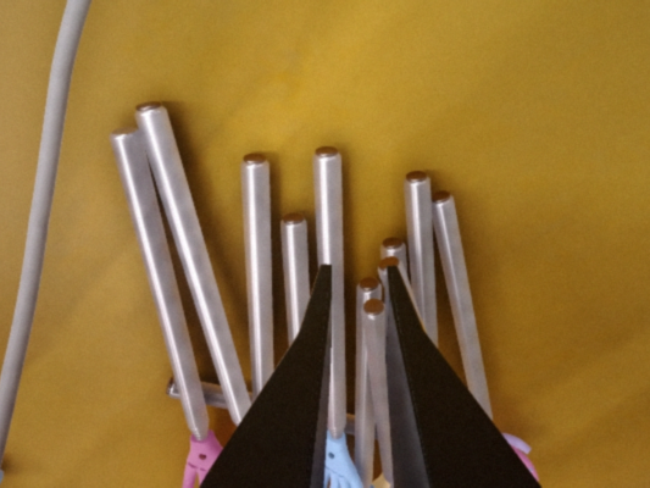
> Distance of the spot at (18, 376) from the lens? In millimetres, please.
121 mm
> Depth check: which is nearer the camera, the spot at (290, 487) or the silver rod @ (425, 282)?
the spot at (290, 487)
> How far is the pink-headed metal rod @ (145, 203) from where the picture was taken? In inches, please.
6.2 in
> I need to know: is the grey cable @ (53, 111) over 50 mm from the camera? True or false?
true
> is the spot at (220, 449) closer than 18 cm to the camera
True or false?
false
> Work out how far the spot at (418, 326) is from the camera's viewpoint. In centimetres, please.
11.7 cm
